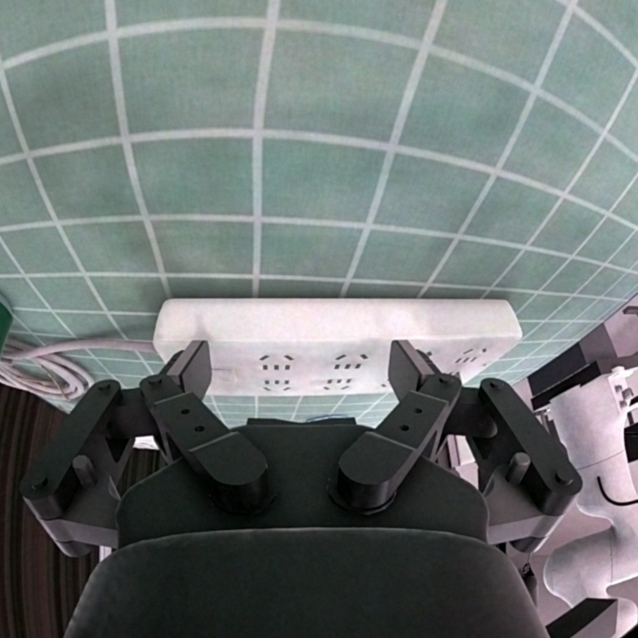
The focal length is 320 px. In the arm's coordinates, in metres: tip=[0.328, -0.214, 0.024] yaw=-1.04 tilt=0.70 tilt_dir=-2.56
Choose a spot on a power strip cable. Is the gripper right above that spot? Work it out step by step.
Power strip cable: pixel (43, 350)
Going straight down, the gripper lands at: (297, 292)
Gap right in the picture ≈ -0.208 m
Gap up in the picture ≈ -0.052 m
Picture right, in the arm's axes = (cos(yaw), sin(yaw)) = (cos(-1.04), sin(-1.04)) = (0.506, -0.862)
Picture up, in the arm's axes = (-sin(yaw), cos(yaw)) = (0.862, 0.506)
Move = gap right × picture right + gap up × picture up = -0.208 × (0.506, -0.862) + (-0.052) × (0.862, 0.506) = (-0.150, 0.153) m
Goal = tip + move = (0.328, -0.214) + (-0.150, 0.153) = (0.178, -0.061) m
Distance to move = √((-0.150)² + 0.153²) = 0.214 m
Lined up (within 0.02 m)? 0.214 ≥ 0.02, so no
